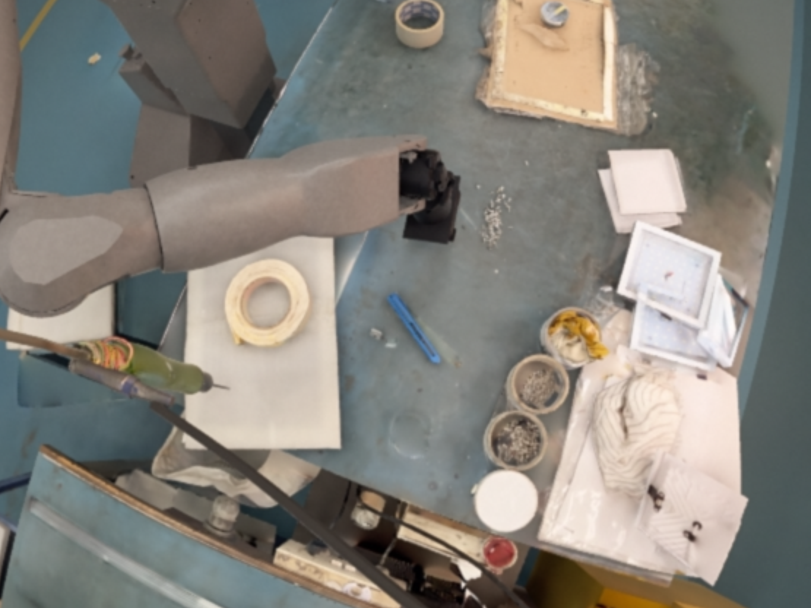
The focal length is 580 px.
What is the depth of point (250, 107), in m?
1.122
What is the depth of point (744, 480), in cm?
162.2
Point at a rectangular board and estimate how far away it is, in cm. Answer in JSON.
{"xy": [557, 78], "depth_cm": 97.1}
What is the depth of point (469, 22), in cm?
99.4
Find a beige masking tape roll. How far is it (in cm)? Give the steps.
Position in the image: (265, 272)
Opposite edges: (268, 258), (268, 347)
Size in pixels = 347 - 258 = 89 px
True size ≈ 13.7 cm
Depth = focal length × true size / size in pixels = 580 × 13.7 / 89 = 89.3 cm
